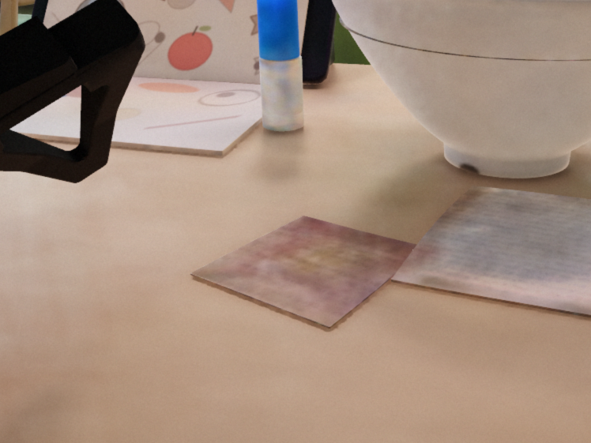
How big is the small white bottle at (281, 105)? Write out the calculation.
True size ≈ 4.4 cm
Opposite edges: (280, 60), (283, 130)
Apparent size = √((283 − 280)² + (130 − 60)²) = 70 px
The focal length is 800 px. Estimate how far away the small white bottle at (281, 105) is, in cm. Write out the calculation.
Depth = focal length × true size ÷ apparent size = 800 × 4.4 ÷ 70 = 50.3 cm
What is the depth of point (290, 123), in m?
0.504
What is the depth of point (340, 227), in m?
0.369
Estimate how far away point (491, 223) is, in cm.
37.3
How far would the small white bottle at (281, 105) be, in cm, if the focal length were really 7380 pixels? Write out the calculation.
Depth = focal length × true size ÷ apparent size = 7380 × 4.4 ÷ 70 = 463.9 cm
